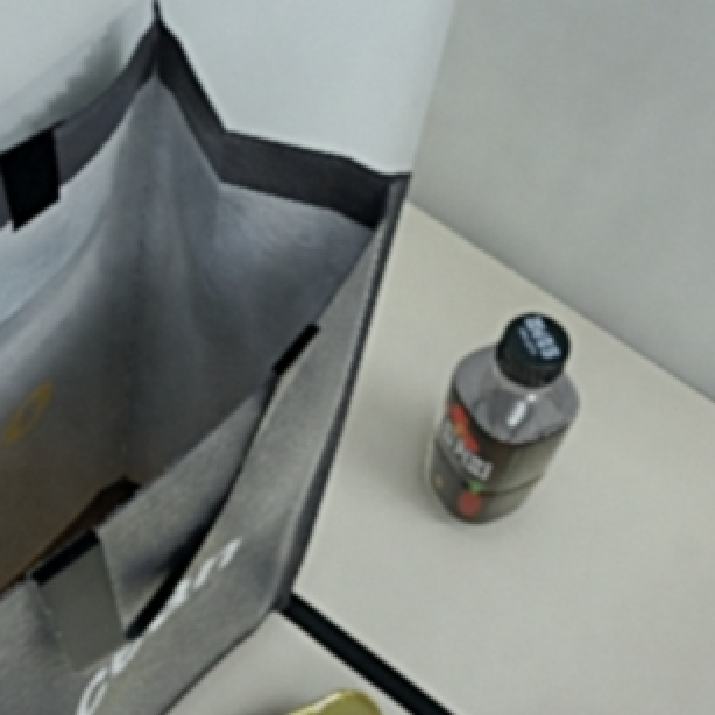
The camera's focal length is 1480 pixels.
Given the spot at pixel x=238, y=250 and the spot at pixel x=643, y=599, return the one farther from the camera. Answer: spot at pixel x=643, y=599
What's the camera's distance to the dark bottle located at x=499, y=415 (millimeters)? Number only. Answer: 836
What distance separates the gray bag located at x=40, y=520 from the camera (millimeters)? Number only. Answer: 838
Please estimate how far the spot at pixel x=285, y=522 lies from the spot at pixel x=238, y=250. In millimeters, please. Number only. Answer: 179
